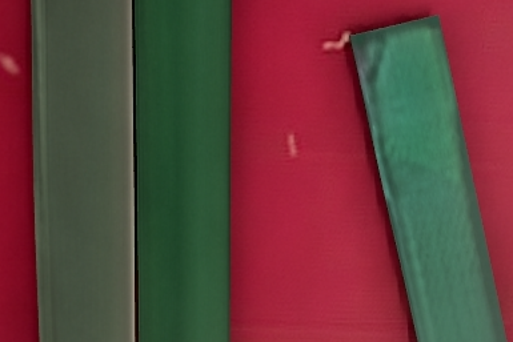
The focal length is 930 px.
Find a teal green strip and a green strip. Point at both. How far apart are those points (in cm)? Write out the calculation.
Teal green strip: pixel (404, 132), depth ≈ 16.4 cm
Green strip: pixel (171, 27), depth ≈ 16.1 cm
Difference across the image ≈ 4.5 cm
Depth difference = 16.4 − 16.1 = 0.3 cm
Straight-line distance = √(difference across the image² + depth difference²) = √(4.5² + 0.3²) = 4.5 cm
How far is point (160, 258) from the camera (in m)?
0.167
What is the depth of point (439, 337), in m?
0.170
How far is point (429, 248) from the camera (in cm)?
16.8
